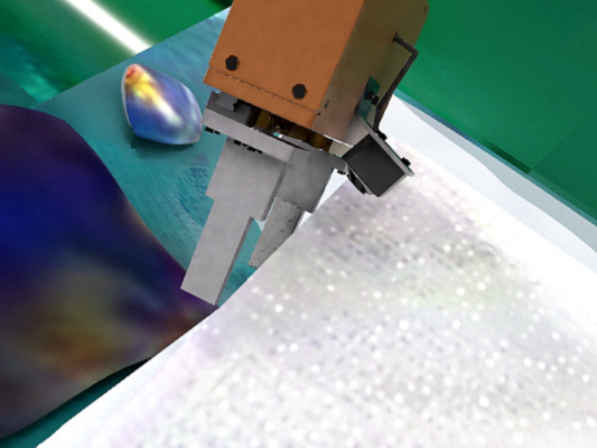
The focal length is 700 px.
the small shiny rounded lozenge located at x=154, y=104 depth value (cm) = 73
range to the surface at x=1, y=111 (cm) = 61
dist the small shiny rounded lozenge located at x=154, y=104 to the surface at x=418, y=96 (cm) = 136
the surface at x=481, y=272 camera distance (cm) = 36
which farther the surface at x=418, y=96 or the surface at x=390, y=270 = surface at x=418, y=96
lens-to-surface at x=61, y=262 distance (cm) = 59
